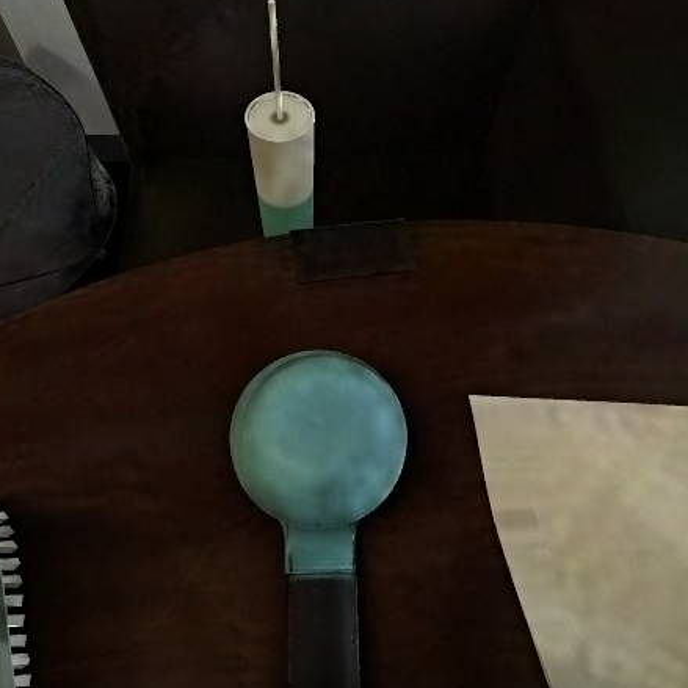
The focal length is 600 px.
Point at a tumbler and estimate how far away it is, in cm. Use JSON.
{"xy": [282, 210], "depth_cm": 88.4}
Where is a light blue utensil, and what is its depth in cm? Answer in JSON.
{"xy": [326, 406], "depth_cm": 18.6}
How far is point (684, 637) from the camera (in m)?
0.193
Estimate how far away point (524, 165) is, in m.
1.007
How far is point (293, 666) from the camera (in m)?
0.184
